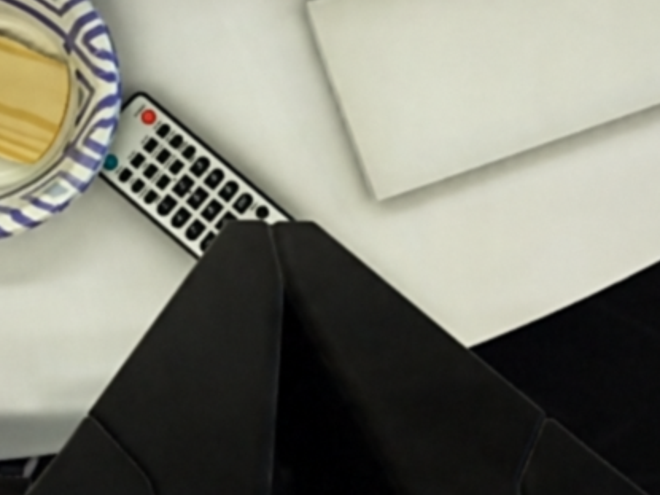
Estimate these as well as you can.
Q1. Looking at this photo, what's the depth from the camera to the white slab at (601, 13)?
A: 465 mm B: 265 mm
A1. A: 465 mm

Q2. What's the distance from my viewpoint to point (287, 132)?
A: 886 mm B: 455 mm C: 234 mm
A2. B: 455 mm

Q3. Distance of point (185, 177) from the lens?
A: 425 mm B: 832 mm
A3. A: 425 mm

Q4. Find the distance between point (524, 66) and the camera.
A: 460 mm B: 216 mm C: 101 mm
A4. A: 460 mm

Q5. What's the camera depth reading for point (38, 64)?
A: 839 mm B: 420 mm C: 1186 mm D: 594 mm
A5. B: 420 mm

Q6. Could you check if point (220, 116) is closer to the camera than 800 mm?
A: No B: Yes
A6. B: Yes

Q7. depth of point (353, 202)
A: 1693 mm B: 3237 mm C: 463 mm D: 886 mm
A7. C: 463 mm

